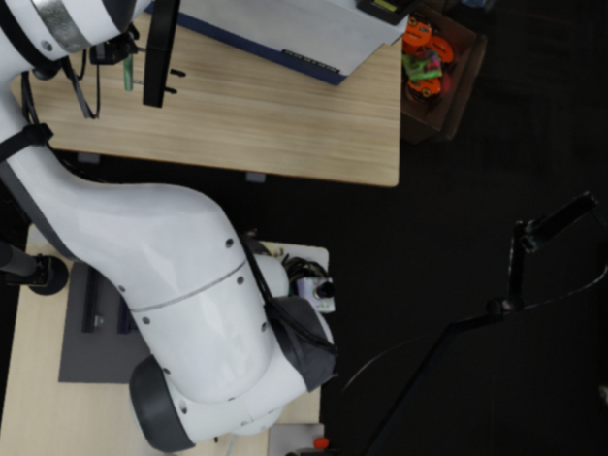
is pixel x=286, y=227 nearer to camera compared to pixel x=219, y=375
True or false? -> False.
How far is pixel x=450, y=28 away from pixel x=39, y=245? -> Approximately 180.0 centimetres.
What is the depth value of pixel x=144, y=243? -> Estimated at 43.9 centimetres.
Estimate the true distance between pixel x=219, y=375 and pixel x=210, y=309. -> That's roughly 5.8 centimetres.
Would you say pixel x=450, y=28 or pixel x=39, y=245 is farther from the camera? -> It would be pixel x=450, y=28.
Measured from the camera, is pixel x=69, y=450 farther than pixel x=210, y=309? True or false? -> True.
